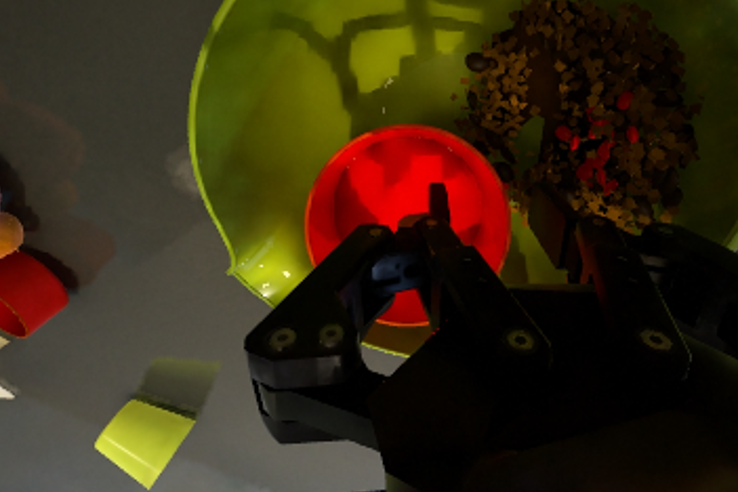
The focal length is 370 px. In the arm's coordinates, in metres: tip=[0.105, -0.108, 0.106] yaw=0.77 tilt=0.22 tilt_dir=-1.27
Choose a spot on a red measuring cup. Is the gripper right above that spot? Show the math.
Red measuring cup: at (7, 280)
Spot straight below the gripper: (485, 184)
Error right in the image ~ -0.354 m
Error up in the image ~ -0.116 m
Image right, in the arm's axes = (cos(yaw), sin(yaw)) = (cos(0.77), sin(0.77)) = (0.718, 0.696)
Image up, in the arm's axes = (-sin(yaw), cos(yaw)) = (-0.696, 0.718)
Move = error right * image right + error up * image up = -0.354 * (0.718, 0.696) + (-0.116) * (-0.696, 0.718) = (-0.173, -0.330) m
Goal = tip + move = (0.105, -0.108) + (-0.173, -0.330) = (-0.068, -0.438) m
Distance to move = sqrt((-0.173)**2 + (-0.330)**2) = 0.373 m
Lined up (within 0.02 m)? 0.373 >= 0.02, so no
